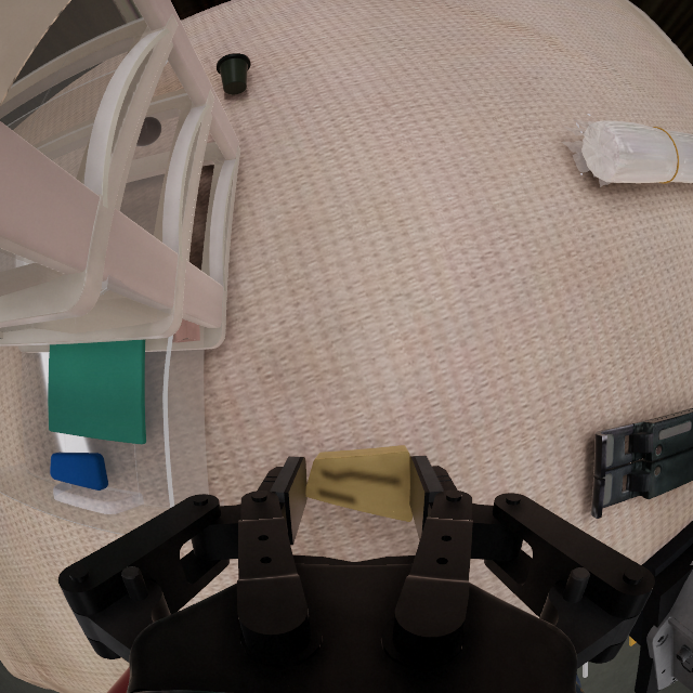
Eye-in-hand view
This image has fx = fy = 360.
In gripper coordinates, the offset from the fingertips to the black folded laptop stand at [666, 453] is 236 mm right, 27 mm down and 49 mm forward.
